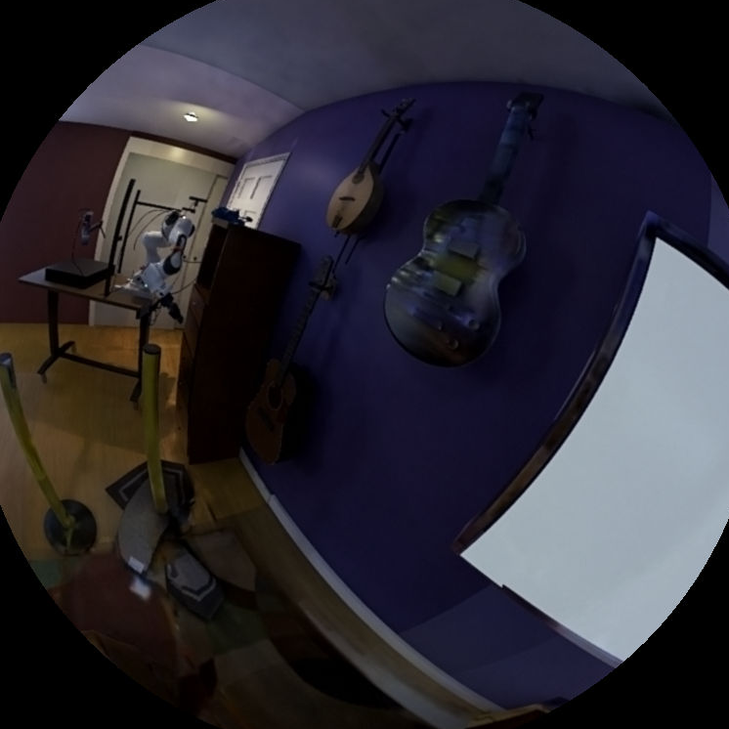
Q1. Let me know the depth of the brown acoustic guitar at pixel (273,407).
A1. 115.6 centimetres

Q2. How much further away from here is the wooden cabinet at pixel (247,278) than the yellow post at pixel (149,406)?
A2. 37.5 centimetres

Q3. Estimate depth: the point at (322,398).
A3. 116.5 centimetres

Q4. Say the depth of the point at (623,237).
A4. 43.0 centimetres

Q5. How far is the point at (377,485) from where the picture was taken?
A5. 97.3 centimetres

Q6. The point at (348,574) and the point at (586,217): which of them is farther from the lens?
A6. the point at (348,574)

Q7. What depth does the camera see the point at (190,387) at?
A7. 123.8 centimetres

